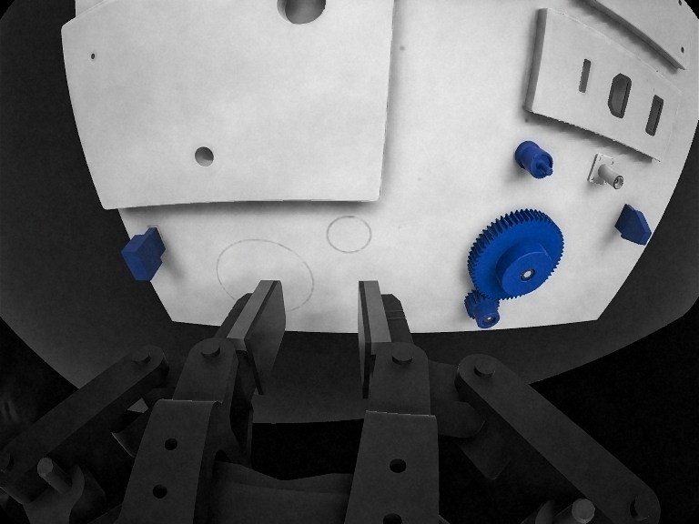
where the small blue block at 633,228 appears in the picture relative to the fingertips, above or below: Above.
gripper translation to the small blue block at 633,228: 0.19 metres to the right; 0.03 metres up; 0.03 metres forward.
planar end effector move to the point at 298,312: 0.02 metres to the left; 0.05 metres down.
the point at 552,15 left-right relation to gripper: Right.
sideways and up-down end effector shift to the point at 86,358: 0.38 metres to the left; 0.19 metres down.
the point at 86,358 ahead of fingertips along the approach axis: 0.13 metres.
